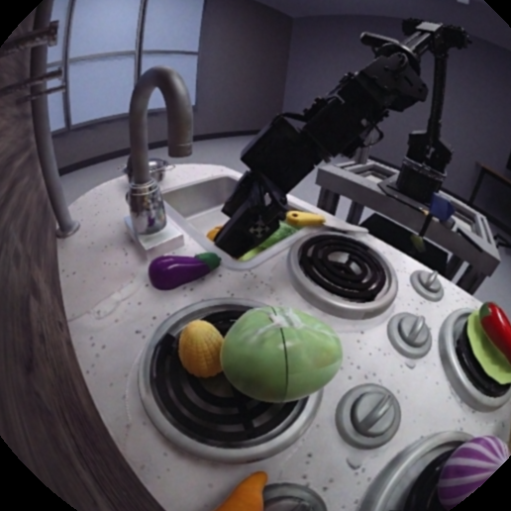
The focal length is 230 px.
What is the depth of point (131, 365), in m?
0.134
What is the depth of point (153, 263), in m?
0.201
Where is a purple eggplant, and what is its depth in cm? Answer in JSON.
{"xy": [178, 267], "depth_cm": 20.4}
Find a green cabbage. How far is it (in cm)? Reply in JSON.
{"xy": [260, 369], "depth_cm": 9.0}
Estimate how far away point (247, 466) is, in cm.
8.9
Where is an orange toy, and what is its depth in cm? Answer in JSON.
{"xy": [250, 488], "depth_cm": 6.6}
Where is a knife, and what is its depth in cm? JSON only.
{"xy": [293, 220], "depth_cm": 30.7}
